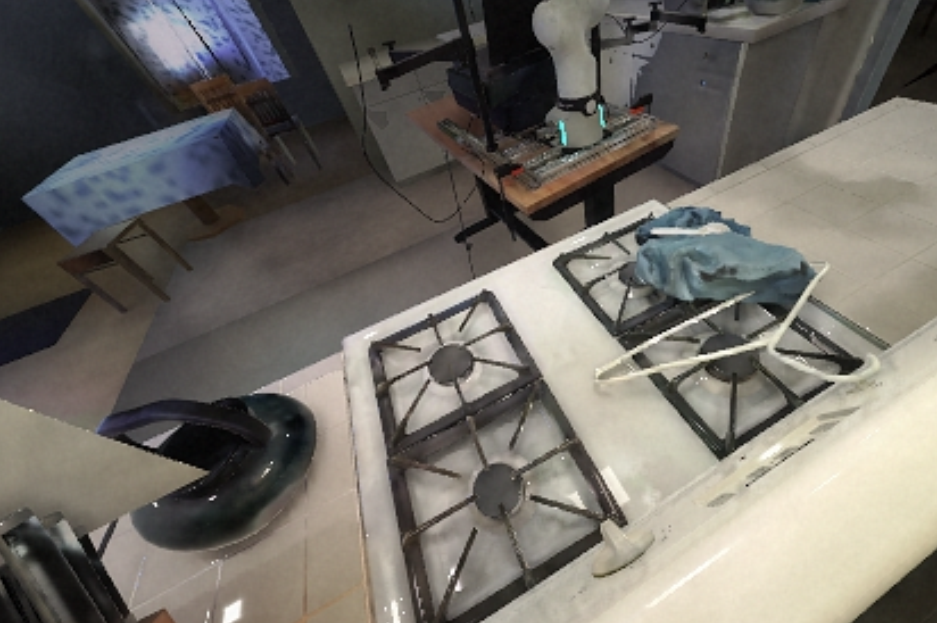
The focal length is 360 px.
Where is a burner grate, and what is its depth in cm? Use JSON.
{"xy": [526, 374], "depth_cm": 58.4}
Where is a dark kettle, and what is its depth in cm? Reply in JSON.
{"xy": [280, 417], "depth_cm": 54.3}
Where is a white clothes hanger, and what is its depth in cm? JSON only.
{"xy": [760, 342], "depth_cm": 44.7}
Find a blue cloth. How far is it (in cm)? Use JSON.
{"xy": [681, 276], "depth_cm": 58.5}
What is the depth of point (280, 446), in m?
0.509
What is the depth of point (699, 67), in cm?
191.3
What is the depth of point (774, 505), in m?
0.212
